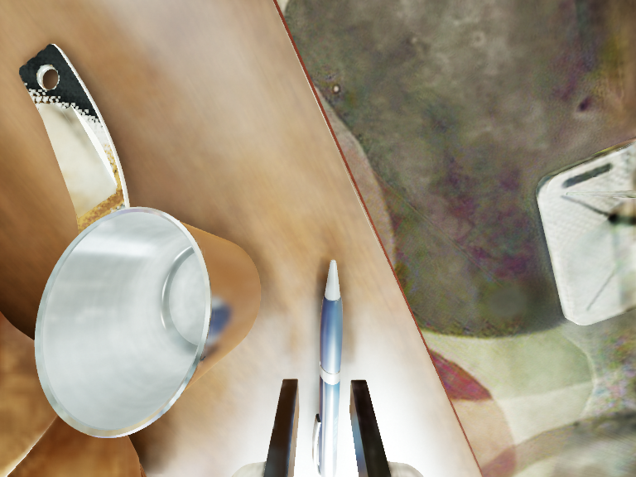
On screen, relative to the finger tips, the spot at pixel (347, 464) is lower.
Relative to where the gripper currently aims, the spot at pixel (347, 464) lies 15 mm to the right and 71 mm down.
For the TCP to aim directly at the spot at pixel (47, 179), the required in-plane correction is 112 mm to the left and 99 mm up.
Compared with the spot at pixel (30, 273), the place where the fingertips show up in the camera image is lower.
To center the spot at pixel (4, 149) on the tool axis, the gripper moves 125 mm to the left and 110 mm up.
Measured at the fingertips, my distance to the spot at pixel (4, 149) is 167 mm.
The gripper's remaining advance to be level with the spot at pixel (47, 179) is 11 mm.
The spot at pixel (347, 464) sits 115 mm from the camera.
